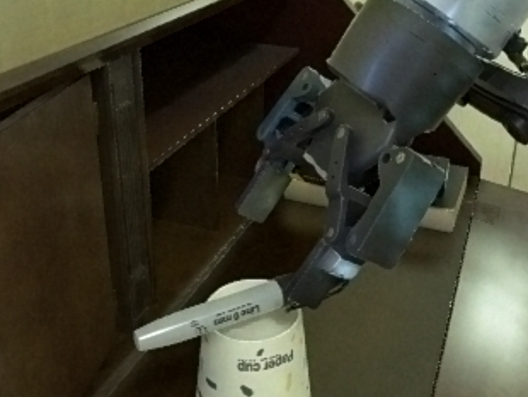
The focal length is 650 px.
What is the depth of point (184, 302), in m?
0.570
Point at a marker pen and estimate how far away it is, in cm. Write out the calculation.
Pixel: (258, 297)
Edges: (134, 341), (280, 292)
Apparent size = √((280 − 134)² + (341 − 292)²) = 154 px
Physical size ≈ 8.6 cm
Depth = focal length × physical size ÷ apparent size = 650 × 8.6 ÷ 154 = 36.3 cm
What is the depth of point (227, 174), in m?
0.792
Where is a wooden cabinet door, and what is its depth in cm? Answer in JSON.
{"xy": [0, 249], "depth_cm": 35.0}
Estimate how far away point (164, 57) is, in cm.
78.5
